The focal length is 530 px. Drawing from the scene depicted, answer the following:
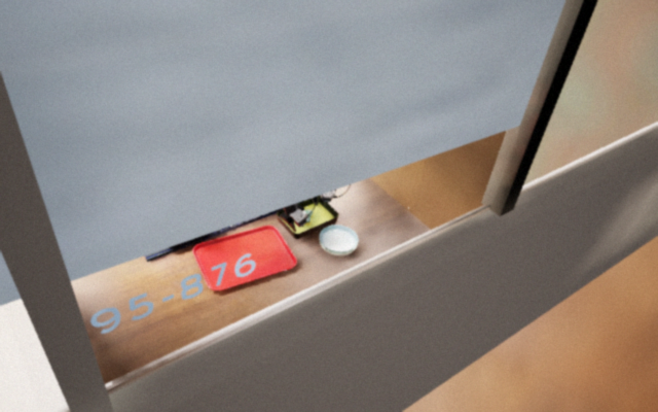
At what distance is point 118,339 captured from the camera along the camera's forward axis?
6.538ft

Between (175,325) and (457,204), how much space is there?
1335mm

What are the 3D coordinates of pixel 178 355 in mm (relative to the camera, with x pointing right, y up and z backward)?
(-433, -430, -1520)

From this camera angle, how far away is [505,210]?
2.176 meters

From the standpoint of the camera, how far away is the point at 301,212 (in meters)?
2.352

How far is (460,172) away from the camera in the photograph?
92.69 inches

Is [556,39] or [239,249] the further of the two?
[239,249]

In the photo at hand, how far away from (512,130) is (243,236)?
126.9 centimetres

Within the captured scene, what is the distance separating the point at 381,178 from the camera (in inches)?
111.59

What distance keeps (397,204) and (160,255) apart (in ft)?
3.941

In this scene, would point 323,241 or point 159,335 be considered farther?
point 323,241

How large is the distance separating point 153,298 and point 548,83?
1.701 m

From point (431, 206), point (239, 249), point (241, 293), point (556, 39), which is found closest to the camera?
point (556, 39)

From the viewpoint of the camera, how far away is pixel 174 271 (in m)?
2.275

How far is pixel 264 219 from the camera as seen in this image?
8.462 feet

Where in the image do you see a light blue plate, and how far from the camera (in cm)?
(340, 237), 250.4 cm

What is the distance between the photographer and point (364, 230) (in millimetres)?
2585

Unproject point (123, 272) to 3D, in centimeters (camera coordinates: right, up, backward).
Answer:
(-87.2, -28.2, -224.6)
